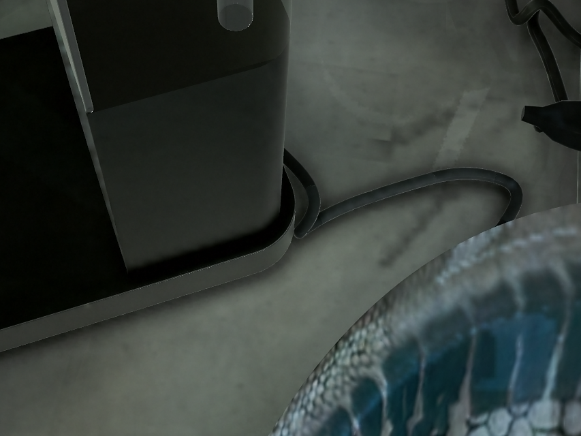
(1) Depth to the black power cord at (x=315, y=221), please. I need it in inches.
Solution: about 22.0 inches
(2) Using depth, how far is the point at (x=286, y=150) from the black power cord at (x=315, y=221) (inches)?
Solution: about 1.8 inches
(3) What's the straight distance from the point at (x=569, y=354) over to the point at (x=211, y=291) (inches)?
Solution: about 10.6 inches
